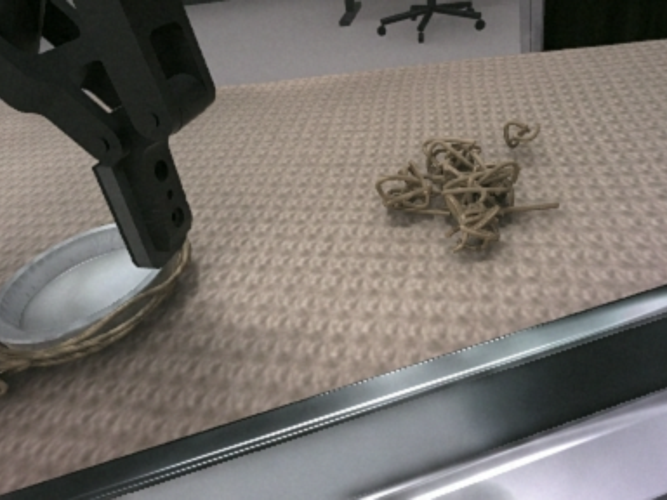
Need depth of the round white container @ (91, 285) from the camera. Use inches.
8 in
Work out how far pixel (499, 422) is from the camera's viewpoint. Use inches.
5 in
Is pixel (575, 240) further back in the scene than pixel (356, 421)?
yes
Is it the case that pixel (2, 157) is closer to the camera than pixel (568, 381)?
no
